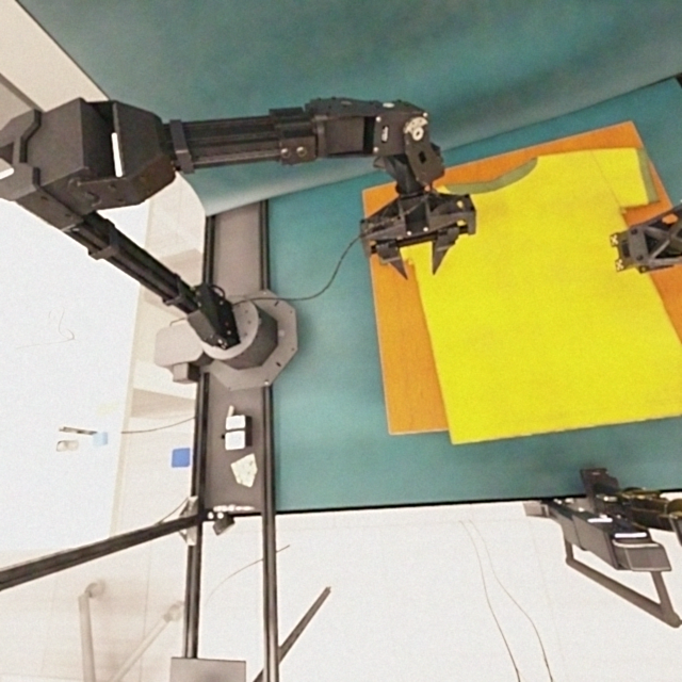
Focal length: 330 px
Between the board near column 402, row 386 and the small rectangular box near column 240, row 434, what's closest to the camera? Closer: the board
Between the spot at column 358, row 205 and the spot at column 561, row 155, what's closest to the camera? Closer: the spot at column 561, row 155
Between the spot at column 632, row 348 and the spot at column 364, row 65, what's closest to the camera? Closer: the spot at column 632, row 348
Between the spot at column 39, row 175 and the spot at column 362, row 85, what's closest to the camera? Closer: the spot at column 39, row 175
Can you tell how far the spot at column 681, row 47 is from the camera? Somewhere near 0.593 meters.
